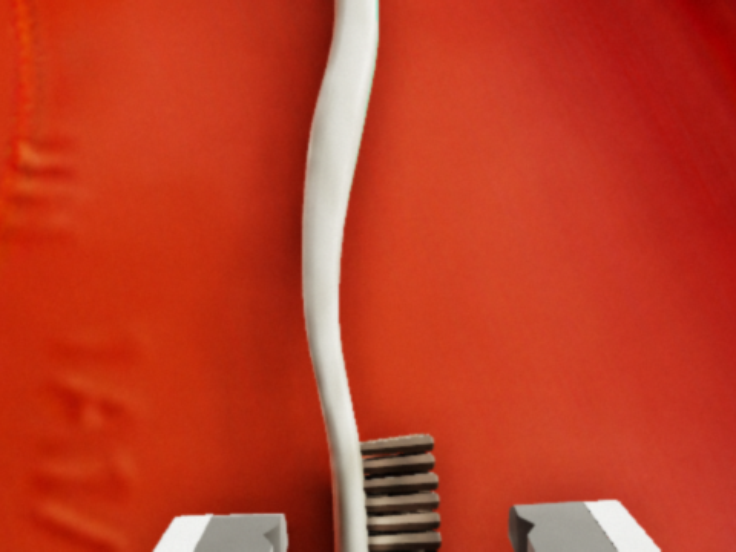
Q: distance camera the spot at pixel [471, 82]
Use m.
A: 0.114 m
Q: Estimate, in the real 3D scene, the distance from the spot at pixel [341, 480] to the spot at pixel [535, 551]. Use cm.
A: 2.8 cm
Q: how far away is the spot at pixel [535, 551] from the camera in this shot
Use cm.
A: 7.1 cm
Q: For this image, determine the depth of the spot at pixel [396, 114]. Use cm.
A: 11.2 cm
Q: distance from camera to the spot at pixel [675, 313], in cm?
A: 10.5 cm
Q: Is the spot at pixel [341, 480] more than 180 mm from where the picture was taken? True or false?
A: false
